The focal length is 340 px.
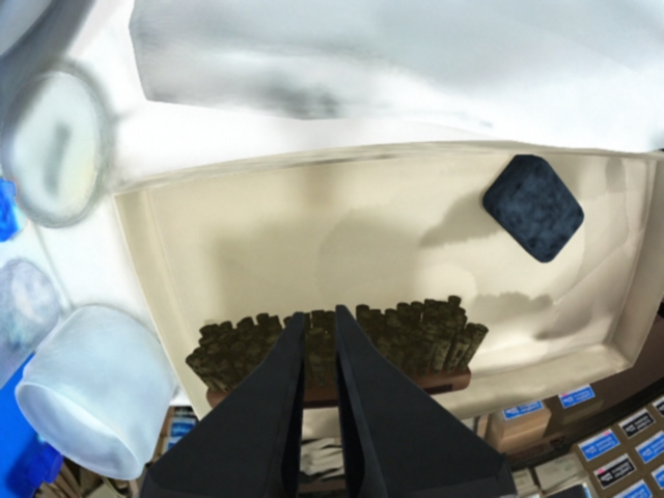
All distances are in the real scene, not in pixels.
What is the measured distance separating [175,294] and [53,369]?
0.085 m

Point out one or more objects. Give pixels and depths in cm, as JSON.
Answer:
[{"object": "round lid", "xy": [58, 132], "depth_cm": 13.9}, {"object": "small dark sponge", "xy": [520, 193], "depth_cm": 13.5}, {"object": "round open container", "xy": [104, 392], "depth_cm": 13.6}]

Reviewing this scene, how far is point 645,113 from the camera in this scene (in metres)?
0.098

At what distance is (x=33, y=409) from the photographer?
5.54 inches

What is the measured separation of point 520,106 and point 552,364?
0.647 ft

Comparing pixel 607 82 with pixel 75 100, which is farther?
pixel 75 100

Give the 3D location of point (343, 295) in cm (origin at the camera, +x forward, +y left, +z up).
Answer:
(18.1, -0.6, -2.5)

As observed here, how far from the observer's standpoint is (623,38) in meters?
0.078

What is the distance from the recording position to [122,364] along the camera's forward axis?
0.157m

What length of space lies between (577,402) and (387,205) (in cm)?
107.4

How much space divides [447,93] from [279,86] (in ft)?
0.200

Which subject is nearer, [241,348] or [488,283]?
[241,348]

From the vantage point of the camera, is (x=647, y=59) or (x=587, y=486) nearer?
(x=647, y=59)

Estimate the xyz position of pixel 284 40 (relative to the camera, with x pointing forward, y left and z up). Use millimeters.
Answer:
(101, 16, 71)

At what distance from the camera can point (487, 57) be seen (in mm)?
98

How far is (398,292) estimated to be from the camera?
182 millimetres

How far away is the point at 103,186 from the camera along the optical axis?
0.154 m

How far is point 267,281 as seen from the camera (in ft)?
0.581
